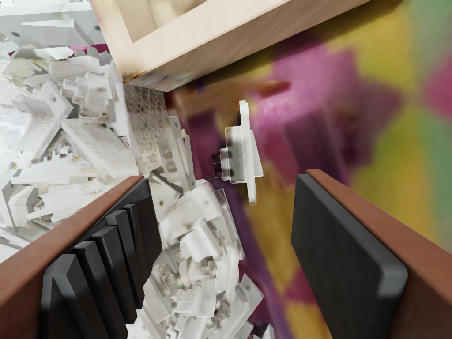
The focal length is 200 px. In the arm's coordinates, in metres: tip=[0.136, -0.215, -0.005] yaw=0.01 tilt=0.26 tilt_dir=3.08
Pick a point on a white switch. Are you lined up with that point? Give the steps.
White switch: pixel (243, 150)
Where the gripper would land: (248, 168)
Gap right in the image ≈ -0.003 m
Gap up in the image ≈ 0.009 m
Image right, in the arm's axes = (cos(yaw), sin(yaw)) = (cos(0.01), sin(0.01)) = (1.000, 0.010)
Image up, in the arm's axes = (-sin(yaw), cos(yaw)) = (-0.010, 1.000)
Move = gap right · image right + gap up · image up = -0.003 · (1.000, 0.010) + 0.009 · (-0.010, 1.000) = (-0.003, 0.009) m
Goal = tip + move = (0.136, -0.215) + (-0.003, 0.009) = (0.133, -0.206) m
Distance to move = √((-0.003)² + 0.009²) = 0.009 m
Lined up (within 0.02 m)? 0.009 < 0.02, so yes
